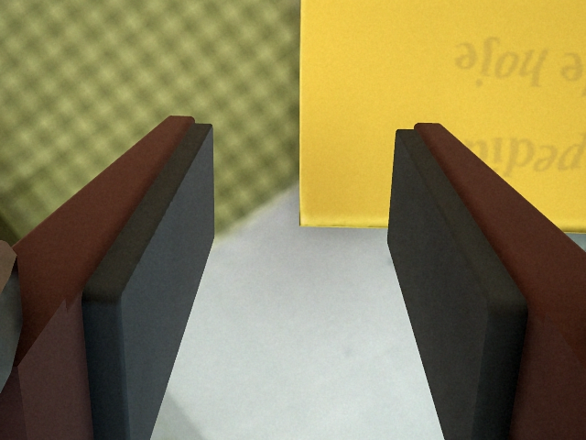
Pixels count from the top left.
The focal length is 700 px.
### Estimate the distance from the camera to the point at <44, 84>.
I'd estimate 15.9 centimeters.

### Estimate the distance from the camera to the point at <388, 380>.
I'd estimate 17.7 centimeters.

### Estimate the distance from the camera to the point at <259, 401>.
I'd estimate 17.9 centimeters.

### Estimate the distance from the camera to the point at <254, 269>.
I'd estimate 17.0 centimeters.

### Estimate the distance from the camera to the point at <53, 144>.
I'd estimate 16.2 centimeters.

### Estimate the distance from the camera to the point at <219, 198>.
I'd estimate 16.5 centimeters.

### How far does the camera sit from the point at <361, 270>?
That's 17.0 centimeters.

